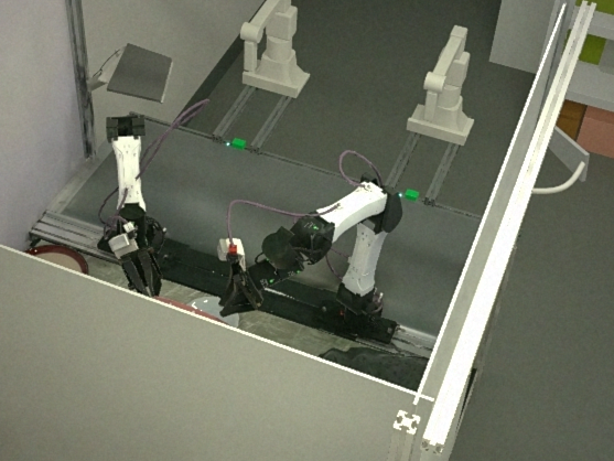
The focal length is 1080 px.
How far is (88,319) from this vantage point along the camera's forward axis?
5.596 feet

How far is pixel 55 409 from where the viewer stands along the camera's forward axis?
6.414ft

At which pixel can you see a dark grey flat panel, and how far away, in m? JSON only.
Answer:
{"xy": [144, 71], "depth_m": 2.846}

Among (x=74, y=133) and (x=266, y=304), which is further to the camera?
(x=74, y=133)

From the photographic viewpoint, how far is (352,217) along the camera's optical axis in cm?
231.7

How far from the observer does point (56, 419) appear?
1980mm

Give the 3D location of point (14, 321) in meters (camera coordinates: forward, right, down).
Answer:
(1.798, -0.485, 0.151)

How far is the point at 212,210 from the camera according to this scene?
2975 millimetres

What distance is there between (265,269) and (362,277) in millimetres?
377

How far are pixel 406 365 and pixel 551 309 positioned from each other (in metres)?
1.397

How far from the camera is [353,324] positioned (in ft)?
8.750

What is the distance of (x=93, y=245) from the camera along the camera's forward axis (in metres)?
2.861

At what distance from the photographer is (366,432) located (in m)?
1.621

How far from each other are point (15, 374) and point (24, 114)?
96.9 centimetres

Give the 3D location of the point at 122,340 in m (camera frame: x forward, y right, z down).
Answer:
(1.709, -0.291, 0.173)

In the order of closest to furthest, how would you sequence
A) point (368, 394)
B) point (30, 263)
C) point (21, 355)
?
1. point (368, 394)
2. point (30, 263)
3. point (21, 355)

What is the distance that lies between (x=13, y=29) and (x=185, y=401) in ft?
3.868

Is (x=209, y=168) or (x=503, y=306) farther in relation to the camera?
(x=503, y=306)
